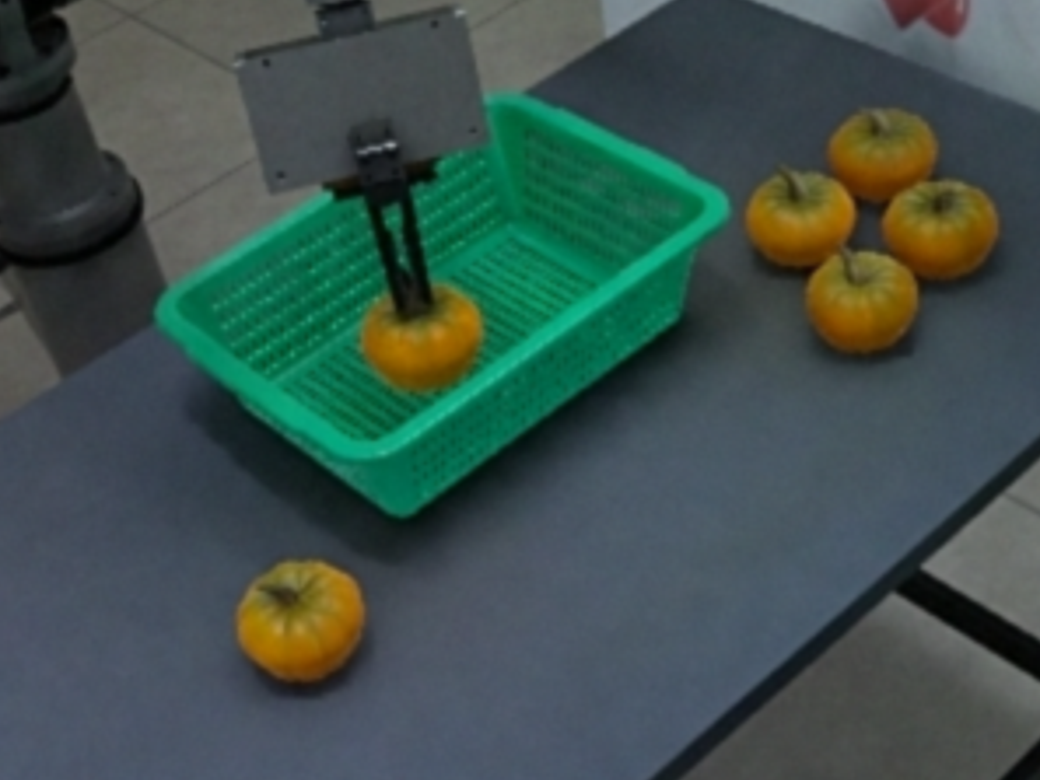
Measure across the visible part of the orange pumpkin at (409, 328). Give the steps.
True span ≈ 7.8 cm
Opposite edges: (372, 304), (471, 370)
Span in the image = sqrt((471 - 372)^2 + (370 - 304)^2) = 119 px
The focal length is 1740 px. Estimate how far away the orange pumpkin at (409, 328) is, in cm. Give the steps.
Depth = focal length * true span / span in the image = 1740 * 7.8 / 119 = 114.1 cm
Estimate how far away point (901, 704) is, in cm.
192.8
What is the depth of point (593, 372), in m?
1.235
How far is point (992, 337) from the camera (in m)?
1.228
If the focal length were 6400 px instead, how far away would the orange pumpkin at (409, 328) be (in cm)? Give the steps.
Depth = focal length * true span / span in the image = 6400 * 7.8 / 119 = 419.5 cm
